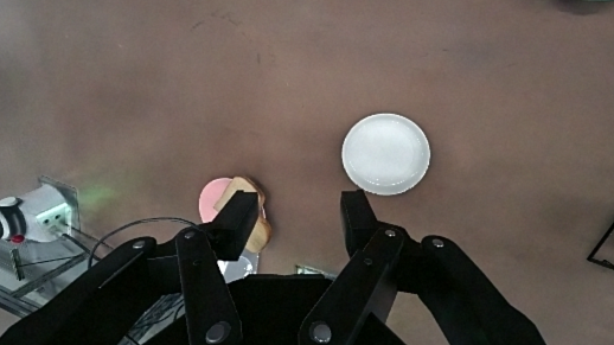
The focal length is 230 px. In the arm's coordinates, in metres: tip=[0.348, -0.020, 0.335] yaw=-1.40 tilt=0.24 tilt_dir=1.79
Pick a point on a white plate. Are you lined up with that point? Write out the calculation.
White plate: at (382, 155)
Where the gripper would land: (350, 126)
Error right in the image ≈ 0.074 m
Error up in the image ≈ -0.066 m
Image right, in the arm's axes = (cos(yaw), sin(yaw)) = (cos(-1.40), sin(-1.40)) = (0.170, -0.985)
Image up, in the arm's axes = (-sin(yaw), cos(yaw)) = (0.985, 0.170)
Move = error right * image right + error up * image up = 0.074 * (0.170, -0.985) + (-0.066) * (0.985, 0.170) = (-0.052, -0.084) m
Target = tip + move = (0.348, -0.020) + (-0.052, -0.084) = (0.296, -0.104) m
Distance to move = sqrt((-0.052)^2 + (-0.084)^2) = 0.099 m
Lined up (within 0.02 m)? 0.099 >= 0.02, so no
